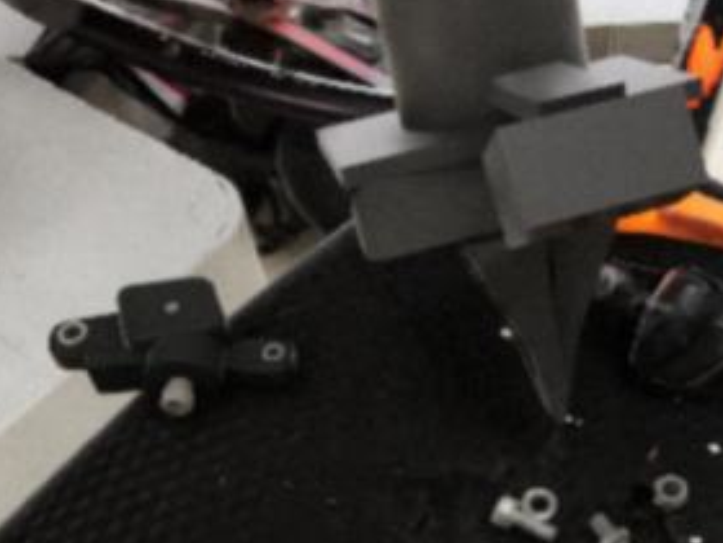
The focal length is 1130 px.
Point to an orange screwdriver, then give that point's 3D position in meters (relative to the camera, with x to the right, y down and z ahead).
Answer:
(708, 226), at (0.136, -0.018, 0.435)

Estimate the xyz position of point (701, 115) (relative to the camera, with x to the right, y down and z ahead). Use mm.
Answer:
(139, -65, 461)

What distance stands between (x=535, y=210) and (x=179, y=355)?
0.646ft

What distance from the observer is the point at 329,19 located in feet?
3.77

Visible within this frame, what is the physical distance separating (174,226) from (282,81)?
122mm

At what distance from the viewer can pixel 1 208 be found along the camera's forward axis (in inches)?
32.85

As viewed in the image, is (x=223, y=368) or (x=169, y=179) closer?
(x=223, y=368)

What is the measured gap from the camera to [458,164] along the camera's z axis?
12.08 inches

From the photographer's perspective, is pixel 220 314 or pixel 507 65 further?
pixel 220 314

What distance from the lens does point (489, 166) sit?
258 mm

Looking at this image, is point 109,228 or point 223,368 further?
point 109,228

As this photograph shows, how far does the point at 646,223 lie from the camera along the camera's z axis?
44.3 cm

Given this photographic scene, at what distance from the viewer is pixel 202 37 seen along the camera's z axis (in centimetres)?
109.7

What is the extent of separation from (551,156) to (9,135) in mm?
716

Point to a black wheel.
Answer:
(274, 3)

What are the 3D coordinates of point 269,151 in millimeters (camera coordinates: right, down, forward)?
(-77, -102, 1023)

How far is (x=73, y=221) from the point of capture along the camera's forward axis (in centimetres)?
81.7

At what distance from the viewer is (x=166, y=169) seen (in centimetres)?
84.2

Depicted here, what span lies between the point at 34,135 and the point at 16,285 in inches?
5.87
